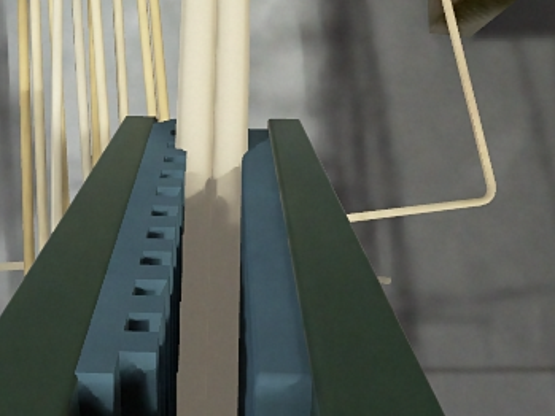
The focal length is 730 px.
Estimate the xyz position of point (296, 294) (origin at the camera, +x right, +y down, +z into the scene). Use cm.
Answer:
(0.1, 0.5, 4.7)

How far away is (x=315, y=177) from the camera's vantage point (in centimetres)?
6.4

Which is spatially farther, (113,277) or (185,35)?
(185,35)

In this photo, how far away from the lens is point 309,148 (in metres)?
0.07

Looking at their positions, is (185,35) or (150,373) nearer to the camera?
(150,373)

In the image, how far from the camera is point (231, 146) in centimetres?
7.0

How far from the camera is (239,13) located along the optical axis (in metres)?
0.07

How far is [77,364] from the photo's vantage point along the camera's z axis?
0.04 metres

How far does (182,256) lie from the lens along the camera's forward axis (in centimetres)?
6.5

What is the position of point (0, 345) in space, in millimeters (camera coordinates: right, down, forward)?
(-15, 7, 38)

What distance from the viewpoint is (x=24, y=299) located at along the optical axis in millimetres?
42

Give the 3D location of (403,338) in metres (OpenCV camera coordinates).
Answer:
(0.007, 0.007, 0.041)

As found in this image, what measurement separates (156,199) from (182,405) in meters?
0.02

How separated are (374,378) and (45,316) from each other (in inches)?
0.73

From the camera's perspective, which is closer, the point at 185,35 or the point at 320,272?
the point at 320,272

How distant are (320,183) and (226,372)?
1.8 cm

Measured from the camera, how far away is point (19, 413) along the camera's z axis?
0.03 meters

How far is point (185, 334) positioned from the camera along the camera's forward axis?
0.06m
